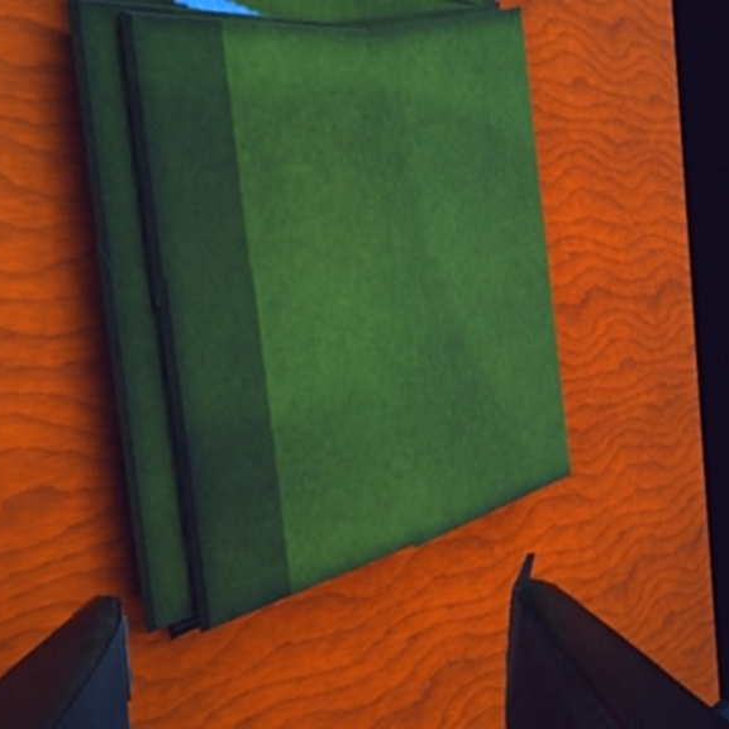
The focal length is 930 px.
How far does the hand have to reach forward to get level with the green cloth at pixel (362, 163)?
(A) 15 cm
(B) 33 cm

(A) 15 cm

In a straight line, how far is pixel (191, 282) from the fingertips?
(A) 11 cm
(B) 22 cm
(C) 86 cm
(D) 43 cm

(A) 11 cm

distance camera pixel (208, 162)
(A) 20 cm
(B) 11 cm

(A) 20 cm

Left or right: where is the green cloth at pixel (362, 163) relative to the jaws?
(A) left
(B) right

(B) right

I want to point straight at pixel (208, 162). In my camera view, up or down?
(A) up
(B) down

(A) up

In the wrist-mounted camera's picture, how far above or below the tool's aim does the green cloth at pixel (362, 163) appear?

up by 1 cm

